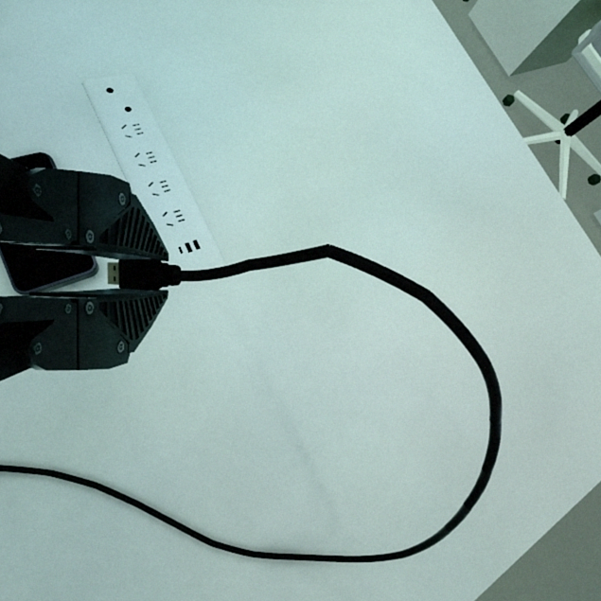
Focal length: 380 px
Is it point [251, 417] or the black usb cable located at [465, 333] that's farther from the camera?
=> Point [251, 417].
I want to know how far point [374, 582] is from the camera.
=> 39.4 cm.
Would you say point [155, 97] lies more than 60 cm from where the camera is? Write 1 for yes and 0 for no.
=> 0
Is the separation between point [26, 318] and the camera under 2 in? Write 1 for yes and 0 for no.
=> 0
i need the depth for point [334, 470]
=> 41.5 cm.
